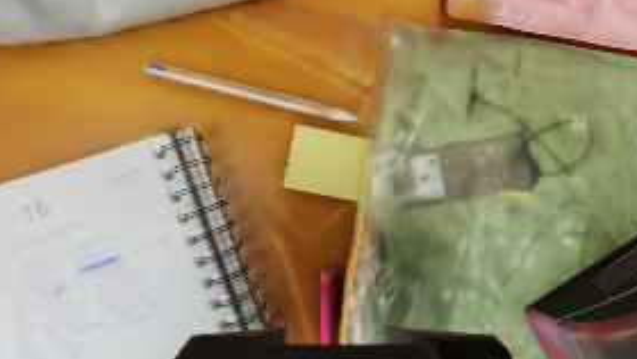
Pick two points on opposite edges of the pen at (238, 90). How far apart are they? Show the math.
Real size ≈ 12.7 cm
Opposite edges: (143, 67), (361, 120)
Apparent size = sqrt((361 - 143)^2 + (120 - 67)^2) = 224 px
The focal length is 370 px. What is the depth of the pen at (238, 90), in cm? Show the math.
Depth = focal length * real size / apparent size = 370 * 12.7 / 224 = 21.0 cm
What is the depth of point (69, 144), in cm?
20.6
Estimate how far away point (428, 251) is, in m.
0.211
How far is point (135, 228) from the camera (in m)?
0.199
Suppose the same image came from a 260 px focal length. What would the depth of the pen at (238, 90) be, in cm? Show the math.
Depth = focal length * real size / apparent size = 260 * 12.7 / 224 = 14.7 cm
